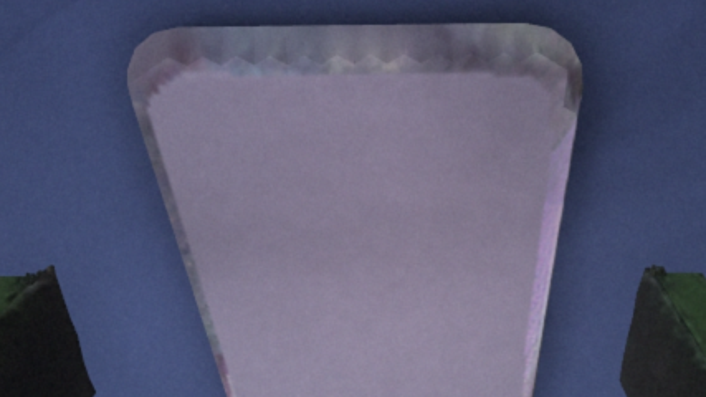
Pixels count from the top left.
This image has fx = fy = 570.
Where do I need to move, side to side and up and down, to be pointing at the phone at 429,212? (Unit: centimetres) 1.1 centimeters to the right, then 0.7 centimeters up.
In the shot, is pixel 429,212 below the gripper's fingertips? No.
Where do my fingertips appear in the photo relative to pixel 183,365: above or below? Above.
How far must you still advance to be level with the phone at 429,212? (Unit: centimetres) 1.3 centimeters.
